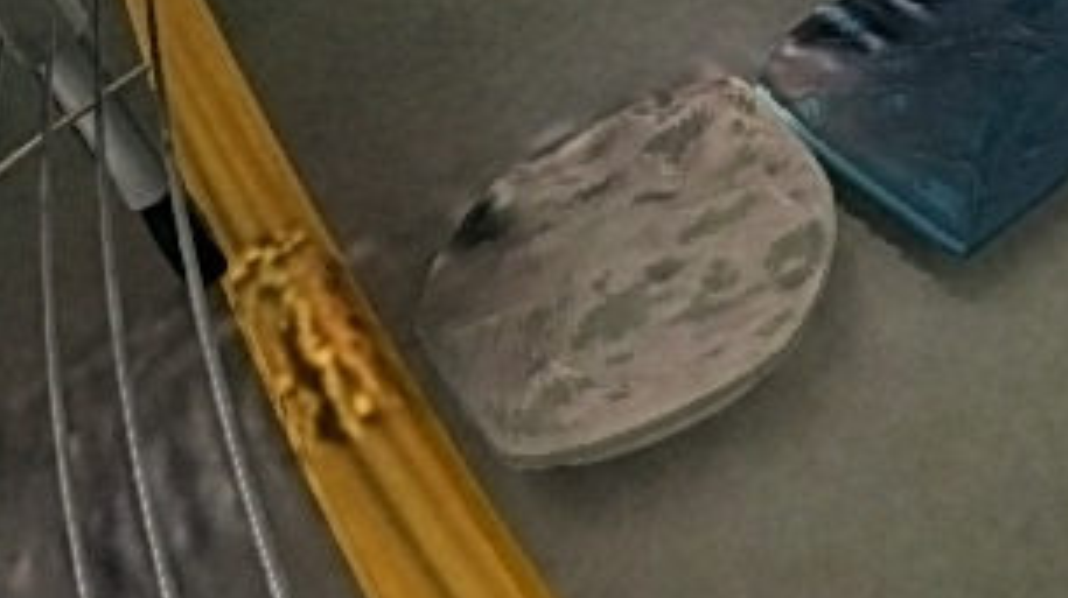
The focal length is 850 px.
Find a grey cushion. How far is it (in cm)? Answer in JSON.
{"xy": [607, 267], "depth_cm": 21.5}
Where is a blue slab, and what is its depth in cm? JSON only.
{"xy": [978, 141], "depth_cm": 26.1}
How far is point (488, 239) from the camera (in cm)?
23.8
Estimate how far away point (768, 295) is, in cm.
21.9
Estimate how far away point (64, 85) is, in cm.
21.4
